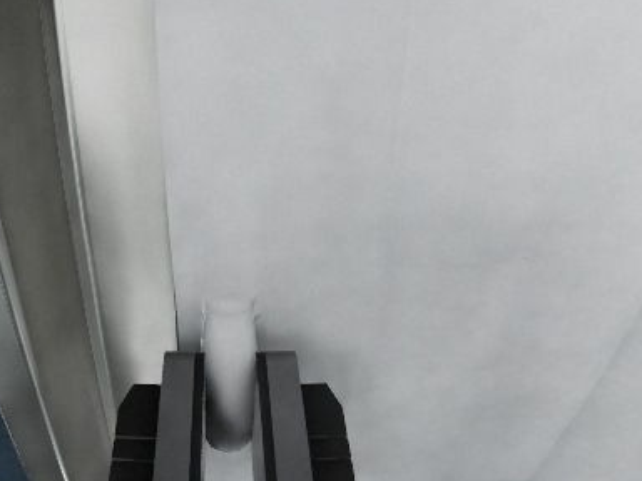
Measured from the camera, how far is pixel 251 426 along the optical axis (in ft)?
0.352

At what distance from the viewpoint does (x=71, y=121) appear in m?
0.104

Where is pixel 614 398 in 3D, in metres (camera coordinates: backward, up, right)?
(-0.165, -0.042, 0.083)

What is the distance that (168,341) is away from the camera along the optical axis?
0.465ft

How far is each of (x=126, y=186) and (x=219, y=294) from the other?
2.8 cm

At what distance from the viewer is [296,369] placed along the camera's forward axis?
0.333 ft

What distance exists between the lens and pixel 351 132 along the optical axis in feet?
0.336

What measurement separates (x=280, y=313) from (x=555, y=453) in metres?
0.122

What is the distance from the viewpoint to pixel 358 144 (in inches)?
4.10

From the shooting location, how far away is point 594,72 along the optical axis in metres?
0.107

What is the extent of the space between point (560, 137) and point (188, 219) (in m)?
0.069

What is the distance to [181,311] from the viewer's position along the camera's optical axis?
10.5cm

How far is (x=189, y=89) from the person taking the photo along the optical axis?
0.087 metres

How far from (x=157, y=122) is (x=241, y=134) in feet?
0.071

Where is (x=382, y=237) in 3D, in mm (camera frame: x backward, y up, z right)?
(-118, 0, 11)

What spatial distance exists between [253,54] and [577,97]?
6.0cm

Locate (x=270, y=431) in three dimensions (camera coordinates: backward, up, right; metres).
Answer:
(-0.092, -0.028, -0.007)
